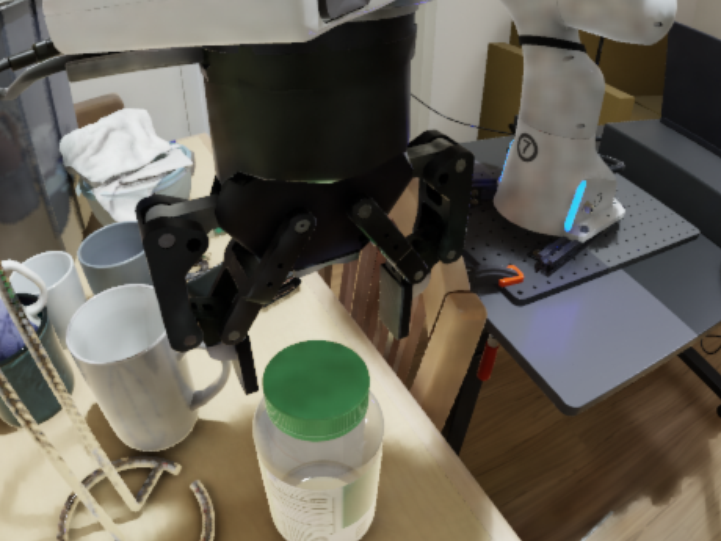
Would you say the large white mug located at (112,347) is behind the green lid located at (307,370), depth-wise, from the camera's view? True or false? true
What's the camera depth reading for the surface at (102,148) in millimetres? 622 mm
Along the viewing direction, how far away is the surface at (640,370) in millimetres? 547 mm
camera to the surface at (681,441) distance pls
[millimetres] 1301 mm
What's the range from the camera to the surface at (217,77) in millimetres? 152 mm
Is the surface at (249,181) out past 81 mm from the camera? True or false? true
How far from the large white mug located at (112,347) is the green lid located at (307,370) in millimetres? 229 mm
